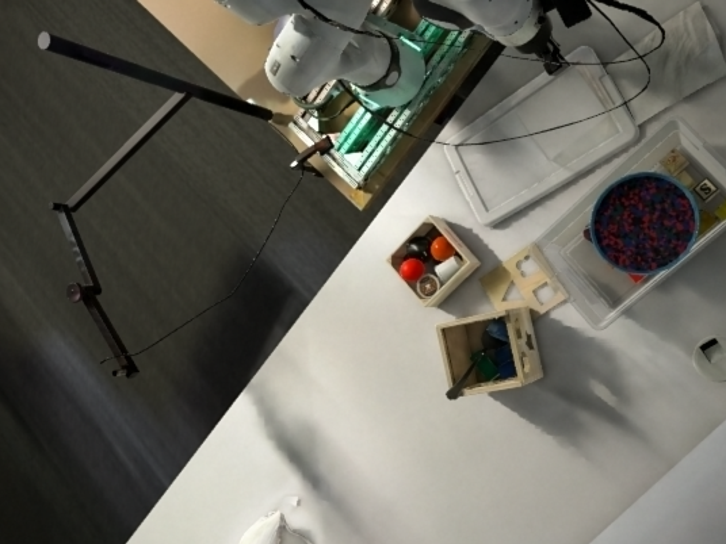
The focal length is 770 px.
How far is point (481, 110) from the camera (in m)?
1.54
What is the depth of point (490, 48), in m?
2.61
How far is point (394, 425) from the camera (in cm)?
165.5
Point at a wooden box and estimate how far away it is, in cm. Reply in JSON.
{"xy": [393, 260], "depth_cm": 158.6}
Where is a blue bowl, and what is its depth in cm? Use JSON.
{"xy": [650, 221], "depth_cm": 132.3}
